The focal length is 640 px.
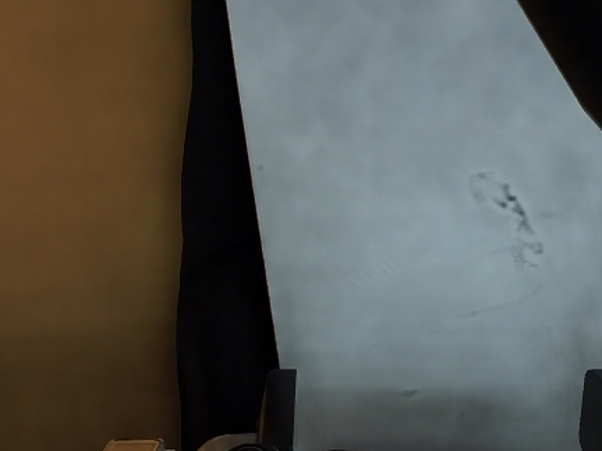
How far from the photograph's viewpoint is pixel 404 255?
0.164m

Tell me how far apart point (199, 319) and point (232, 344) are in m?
0.012

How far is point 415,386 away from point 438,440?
0.018 metres

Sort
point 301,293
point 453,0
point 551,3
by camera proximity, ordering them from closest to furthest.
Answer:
point 551,3, point 453,0, point 301,293

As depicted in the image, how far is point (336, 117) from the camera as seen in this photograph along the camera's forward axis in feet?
0.507

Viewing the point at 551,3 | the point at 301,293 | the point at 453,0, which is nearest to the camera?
the point at 551,3

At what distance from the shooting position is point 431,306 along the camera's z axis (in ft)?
0.549

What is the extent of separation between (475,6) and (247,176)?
71 millimetres

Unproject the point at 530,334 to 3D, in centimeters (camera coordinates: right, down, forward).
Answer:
(6.1, 2.9, 16.9)

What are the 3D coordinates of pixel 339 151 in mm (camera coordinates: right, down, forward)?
(9, -18, 157)

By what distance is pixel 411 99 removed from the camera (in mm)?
153

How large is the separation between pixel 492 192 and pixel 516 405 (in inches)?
2.39

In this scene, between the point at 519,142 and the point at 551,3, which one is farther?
the point at 519,142

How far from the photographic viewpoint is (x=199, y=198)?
175mm

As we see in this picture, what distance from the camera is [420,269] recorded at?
165mm

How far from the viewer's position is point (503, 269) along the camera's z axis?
6.45 inches

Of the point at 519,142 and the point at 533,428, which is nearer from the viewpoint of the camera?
the point at 519,142

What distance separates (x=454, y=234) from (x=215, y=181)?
64mm

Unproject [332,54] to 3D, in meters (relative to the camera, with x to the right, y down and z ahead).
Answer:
(0.007, -0.040, 0.151)

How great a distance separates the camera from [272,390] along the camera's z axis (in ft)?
0.471

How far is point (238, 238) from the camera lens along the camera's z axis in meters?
0.177

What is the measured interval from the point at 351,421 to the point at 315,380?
0.052 ft
